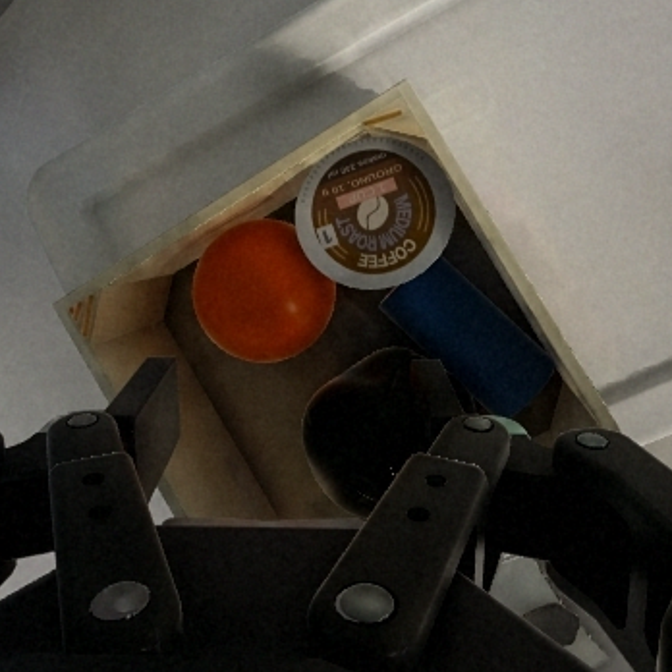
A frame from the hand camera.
In order to align with point column 118, row 149, should the arm translate left or right?
Pretty sure it's left.
In the wrist camera image, what side-to-side and up-down translation aligns the tool tip with the orange toy seen at column 279, row 282? Measure in centimeters.
Slide 0.8cm to the left and 1.7cm up.
Compute the up-down displacement of point column 118, row 149 from the gripper's pointing axis in the gripper's own frame. Measure in centimeters.
Estimate: 5.6cm up.
